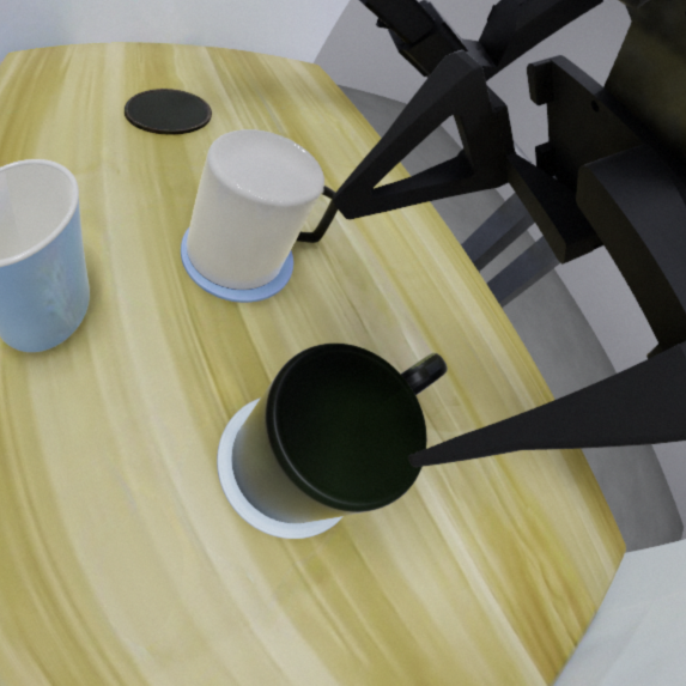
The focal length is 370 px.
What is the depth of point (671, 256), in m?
0.064
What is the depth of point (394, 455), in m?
0.163
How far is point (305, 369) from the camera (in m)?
0.161
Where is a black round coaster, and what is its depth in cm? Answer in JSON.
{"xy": [168, 115], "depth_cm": 31.5}
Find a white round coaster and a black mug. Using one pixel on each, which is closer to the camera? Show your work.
White round coaster: pixel (224, 444), depth ≈ 21.0 cm
Black mug: pixel (328, 422), depth ≈ 15.4 cm
Depths: 15.4 < 21.0
Closer: black mug
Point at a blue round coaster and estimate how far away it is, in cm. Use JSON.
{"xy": [236, 293], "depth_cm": 26.6}
